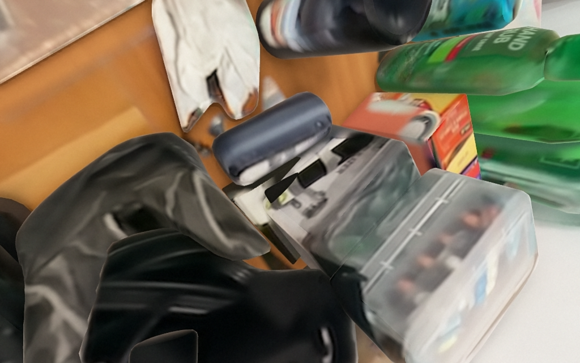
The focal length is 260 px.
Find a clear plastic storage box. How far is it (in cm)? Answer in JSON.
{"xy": [420, 254], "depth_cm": 15.9}
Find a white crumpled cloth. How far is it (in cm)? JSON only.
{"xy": [212, 45], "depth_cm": 18.6}
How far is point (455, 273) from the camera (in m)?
0.143
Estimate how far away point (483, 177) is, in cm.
27.5
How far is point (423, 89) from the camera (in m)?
0.253
